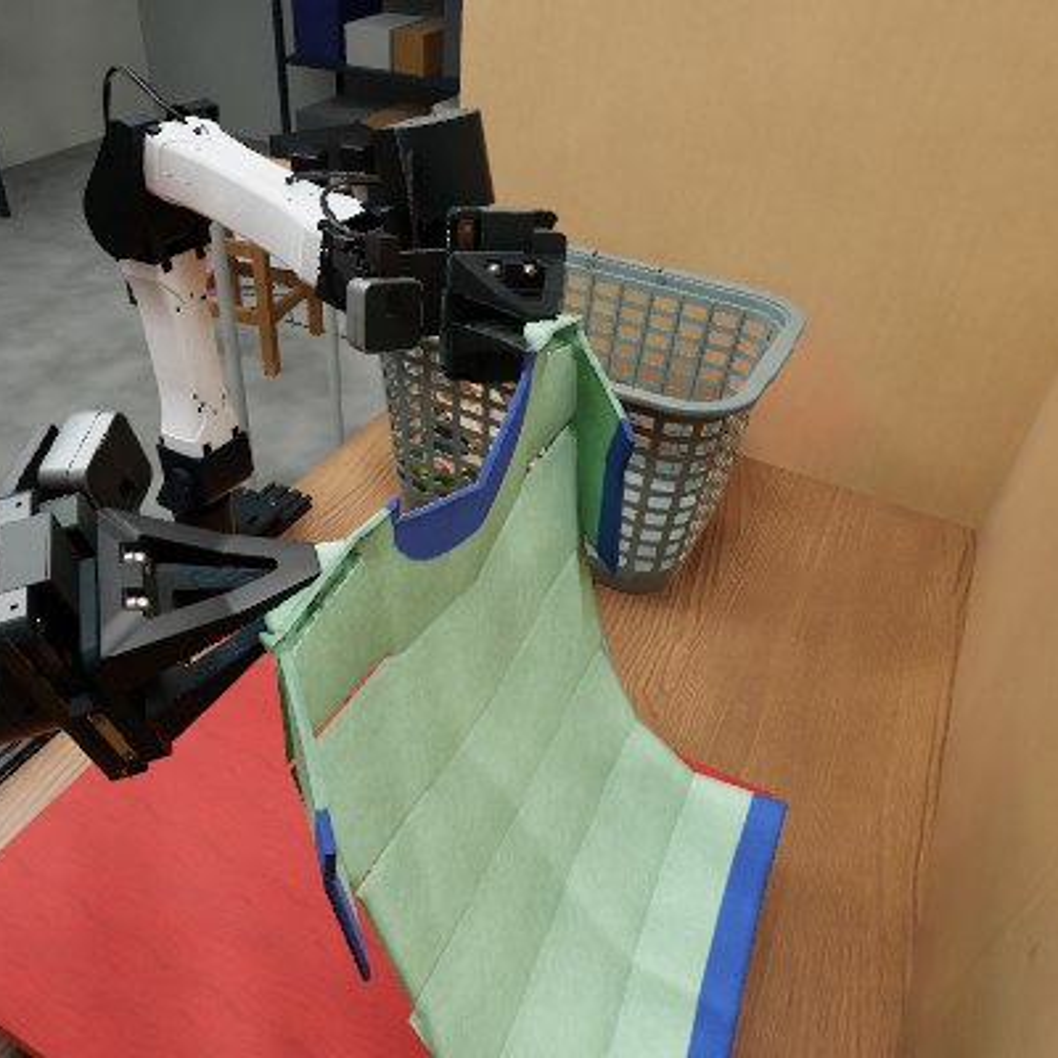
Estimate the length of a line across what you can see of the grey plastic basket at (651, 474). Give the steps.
True size: about 37.5 cm
Opposite edges: (611, 586), (689, 272)
Size in pixels = sqrt((689 - 611)^2 + (586 - 272)^2) = 324 px
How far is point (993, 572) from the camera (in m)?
0.96
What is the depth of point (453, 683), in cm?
44.8
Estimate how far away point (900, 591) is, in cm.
105.4
